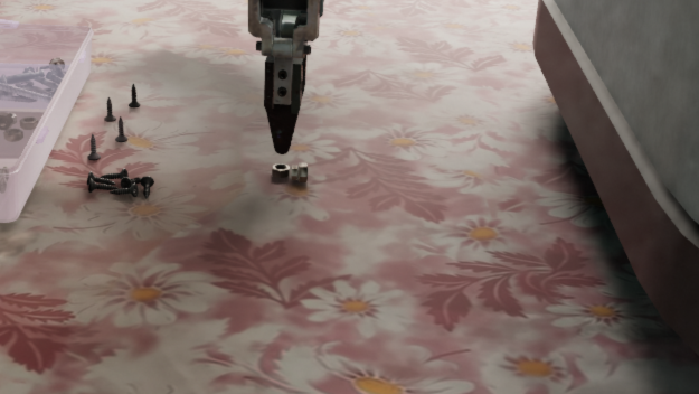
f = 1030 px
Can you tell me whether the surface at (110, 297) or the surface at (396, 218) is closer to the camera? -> The surface at (110, 297).
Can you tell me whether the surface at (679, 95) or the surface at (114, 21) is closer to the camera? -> The surface at (679, 95).
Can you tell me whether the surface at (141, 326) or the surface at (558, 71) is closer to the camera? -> The surface at (141, 326).
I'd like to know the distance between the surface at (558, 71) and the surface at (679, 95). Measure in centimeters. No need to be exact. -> About 21 cm.
